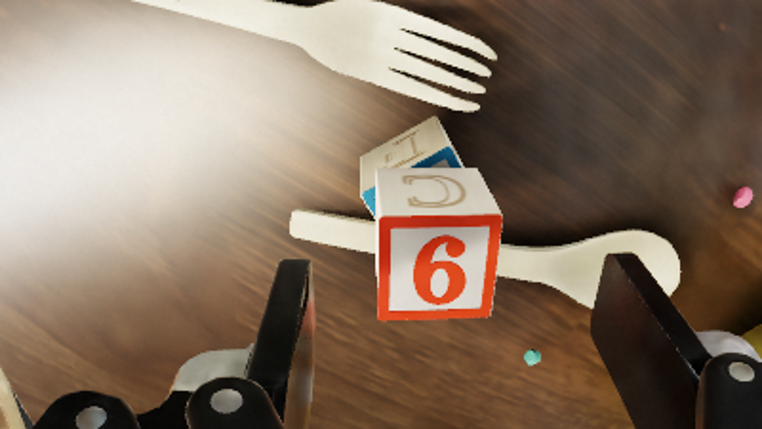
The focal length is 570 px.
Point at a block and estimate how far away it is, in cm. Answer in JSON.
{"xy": [420, 216], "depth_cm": 12.9}
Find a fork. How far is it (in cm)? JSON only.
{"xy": [368, 40], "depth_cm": 17.3}
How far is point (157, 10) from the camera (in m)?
0.171
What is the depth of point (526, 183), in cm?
19.3
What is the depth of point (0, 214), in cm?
19.8
